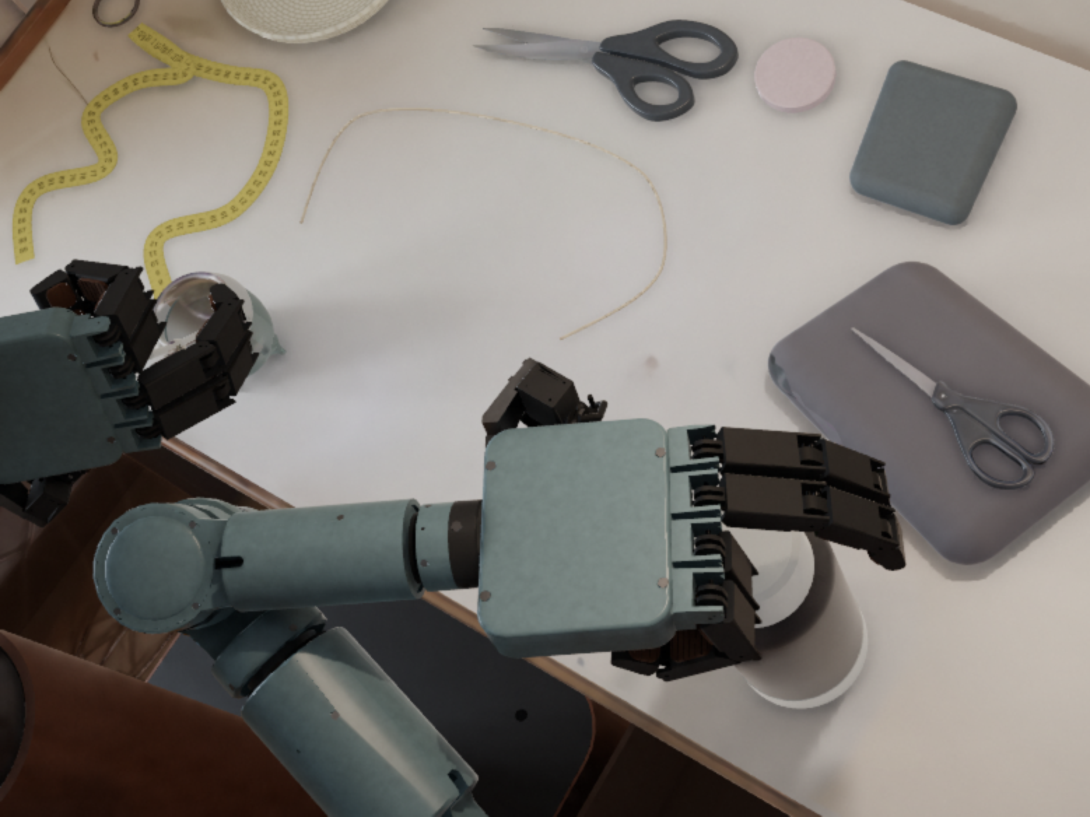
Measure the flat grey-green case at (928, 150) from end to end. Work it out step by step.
Physical size ≈ 11.8 cm
Opposite edges: (906, 211), (957, 75)
Apparent size = sqrt((957 - 906)^2 + (211 - 75)^2) = 145 px
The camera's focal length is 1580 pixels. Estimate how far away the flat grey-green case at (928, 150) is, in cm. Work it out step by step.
Distance from the camera = focal length * physical size / apparent size = 1580 * 11.8 / 145 = 128.6 cm
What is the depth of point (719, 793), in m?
1.723
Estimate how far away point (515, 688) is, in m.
1.597
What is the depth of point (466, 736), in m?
1.589
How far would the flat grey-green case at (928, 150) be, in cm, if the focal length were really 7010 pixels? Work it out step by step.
Distance from the camera = focal length * physical size / apparent size = 7010 * 11.8 / 145 = 570.5 cm
